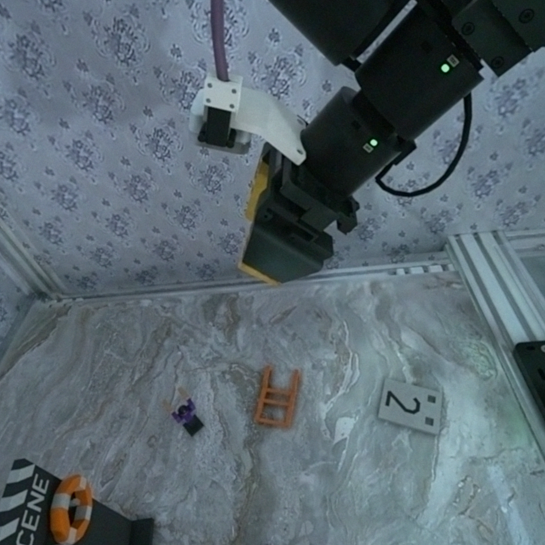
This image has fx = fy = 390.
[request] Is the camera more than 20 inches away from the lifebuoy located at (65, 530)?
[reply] no
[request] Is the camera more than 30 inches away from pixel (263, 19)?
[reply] no
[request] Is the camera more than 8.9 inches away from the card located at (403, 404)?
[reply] yes
